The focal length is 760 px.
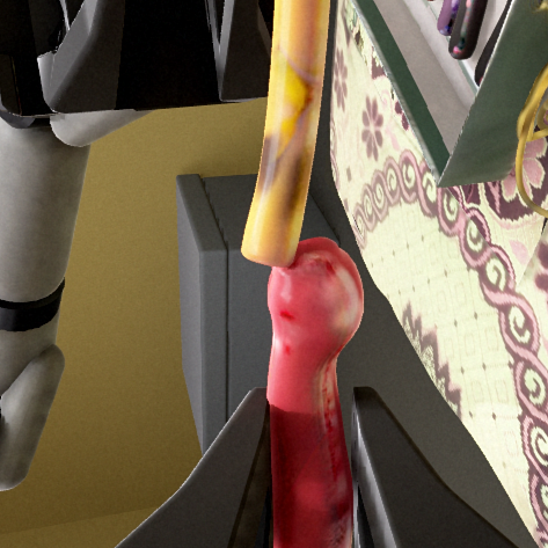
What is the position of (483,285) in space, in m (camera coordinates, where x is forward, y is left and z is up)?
(0.475, -0.133, -0.007)

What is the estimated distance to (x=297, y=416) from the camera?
0.105m

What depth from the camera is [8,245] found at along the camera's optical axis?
17.60 inches

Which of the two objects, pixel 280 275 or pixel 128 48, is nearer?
pixel 280 275

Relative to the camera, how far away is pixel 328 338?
100 millimetres

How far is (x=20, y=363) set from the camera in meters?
0.508

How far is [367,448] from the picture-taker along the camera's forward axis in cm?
9.1

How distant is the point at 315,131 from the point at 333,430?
41 mm

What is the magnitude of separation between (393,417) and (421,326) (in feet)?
1.579

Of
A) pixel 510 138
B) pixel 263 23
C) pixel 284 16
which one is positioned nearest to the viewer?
pixel 284 16

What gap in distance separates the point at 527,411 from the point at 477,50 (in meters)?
0.216

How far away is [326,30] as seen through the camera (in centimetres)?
9.1

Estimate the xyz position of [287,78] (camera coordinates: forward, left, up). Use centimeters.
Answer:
(9.1, -0.2, 2.3)

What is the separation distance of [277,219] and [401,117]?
501 mm

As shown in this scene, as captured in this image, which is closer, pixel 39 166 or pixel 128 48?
pixel 128 48

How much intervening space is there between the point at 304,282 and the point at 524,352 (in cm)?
36.9

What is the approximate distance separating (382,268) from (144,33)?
412 millimetres

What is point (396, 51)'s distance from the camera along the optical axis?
48.6 cm

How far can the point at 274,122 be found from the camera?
94mm

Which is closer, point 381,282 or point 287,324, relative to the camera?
point 287,324

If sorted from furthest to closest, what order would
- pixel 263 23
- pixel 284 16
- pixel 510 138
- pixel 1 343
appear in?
pixel 1 343, pixel 510 138, pixel 263 23, pixel 284 16

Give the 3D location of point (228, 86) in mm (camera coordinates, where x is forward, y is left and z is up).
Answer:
(235, 14, 58)

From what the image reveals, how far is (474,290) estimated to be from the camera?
0.488m
